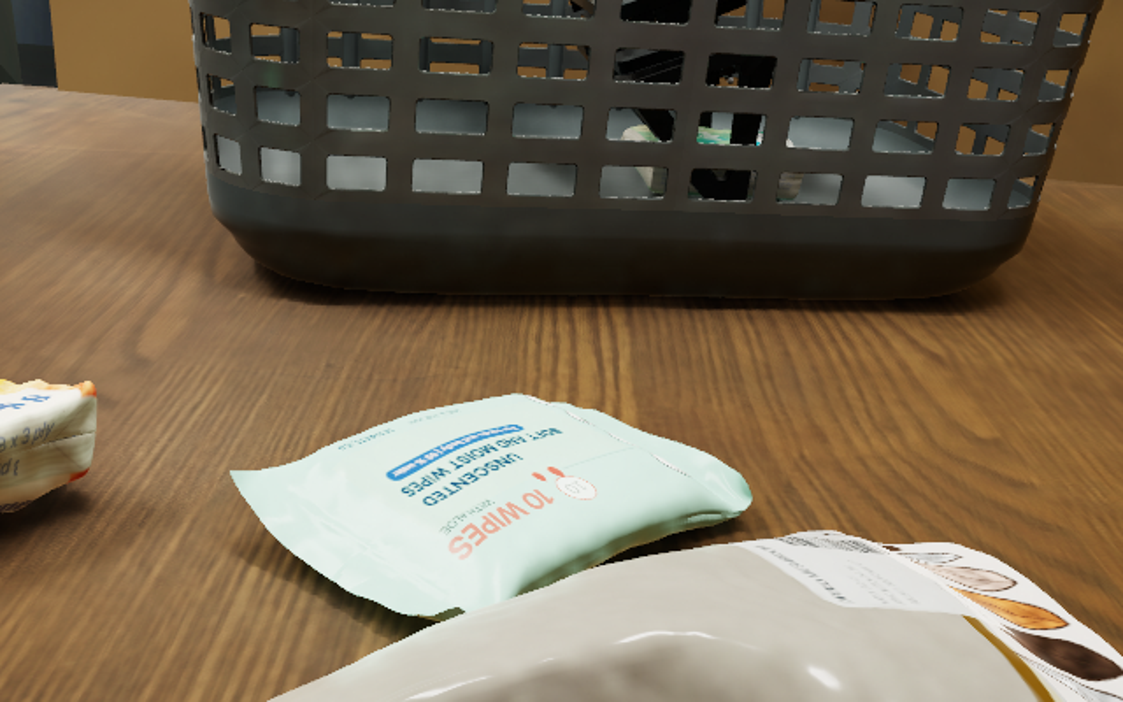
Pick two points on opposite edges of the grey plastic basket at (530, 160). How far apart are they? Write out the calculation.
Physical size: about 38.7 cm
Edges: (203, 150), (1055, 150)
Size in pixels = 1055 - 203 = 852 px
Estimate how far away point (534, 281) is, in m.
0.575
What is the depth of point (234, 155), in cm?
66.5
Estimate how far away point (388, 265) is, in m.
0.558
